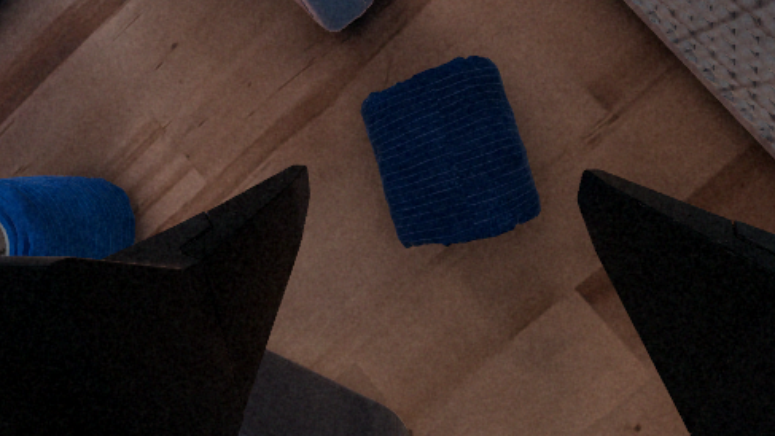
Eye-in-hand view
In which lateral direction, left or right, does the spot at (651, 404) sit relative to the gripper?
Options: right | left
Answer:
right
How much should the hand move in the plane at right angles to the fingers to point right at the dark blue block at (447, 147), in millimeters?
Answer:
Right: 3 mm / up: 6 mm.
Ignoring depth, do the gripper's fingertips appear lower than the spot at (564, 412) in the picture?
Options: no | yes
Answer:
no
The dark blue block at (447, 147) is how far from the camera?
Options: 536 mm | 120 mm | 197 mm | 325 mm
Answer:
120 mm
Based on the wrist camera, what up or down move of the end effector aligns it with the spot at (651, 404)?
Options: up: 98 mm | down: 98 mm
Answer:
down: 98 mm
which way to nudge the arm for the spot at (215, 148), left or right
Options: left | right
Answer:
left
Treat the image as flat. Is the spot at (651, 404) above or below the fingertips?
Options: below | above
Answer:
below
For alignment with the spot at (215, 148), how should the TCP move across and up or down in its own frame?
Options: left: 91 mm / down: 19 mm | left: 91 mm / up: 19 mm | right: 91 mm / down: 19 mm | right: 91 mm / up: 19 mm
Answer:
left: 91 mm / down: 19 mm
